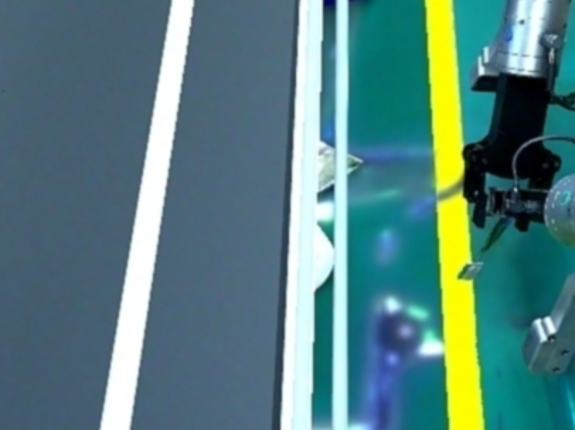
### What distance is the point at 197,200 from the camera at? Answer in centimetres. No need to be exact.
Approx. 56 centimetres.

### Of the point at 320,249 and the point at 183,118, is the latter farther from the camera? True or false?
False.

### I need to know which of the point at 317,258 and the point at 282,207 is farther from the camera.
The point at 317,258.

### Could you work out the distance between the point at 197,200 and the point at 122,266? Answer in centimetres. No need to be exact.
Approx. 7 centimetres.

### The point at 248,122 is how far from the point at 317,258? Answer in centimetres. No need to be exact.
Approx. 46 centimetres.

